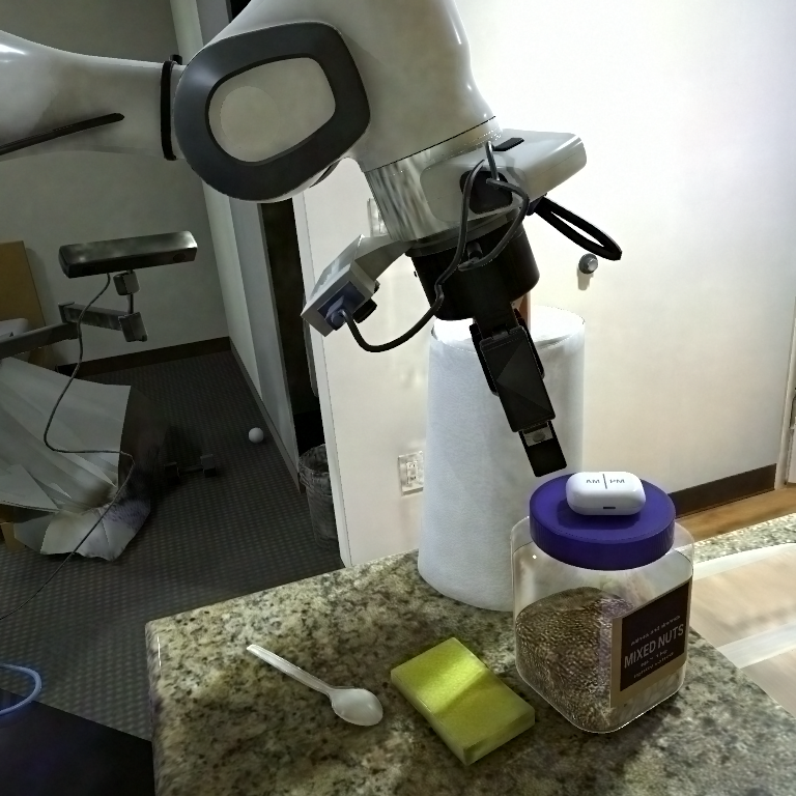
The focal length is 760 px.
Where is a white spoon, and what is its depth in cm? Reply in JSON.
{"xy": [356, 707], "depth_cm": 64.7}
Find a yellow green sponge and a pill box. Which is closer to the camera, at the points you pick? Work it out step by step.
Yellow green sponge: pixel (437, 693), depth: about 64.6 cm
Pill box: pixel (599, 500), depth: about 58.3 cm
Depths: 58.3 < 64.6
Answer: pill box
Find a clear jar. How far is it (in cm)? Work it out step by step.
Pixel: (610, 647)
Edge pixels: (514, 622), (689, 629)
Size in pixels = sqrt((689 - 514)^2 + (629 - 622)^2) = 175 px
Actual size: about 14.1 cm
Distance = focal length * actual size / size in pixels = 760 * 14.1 / 175 = 61.2 cm
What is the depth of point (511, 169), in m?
0.401
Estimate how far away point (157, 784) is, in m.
0.614
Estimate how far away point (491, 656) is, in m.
0.706
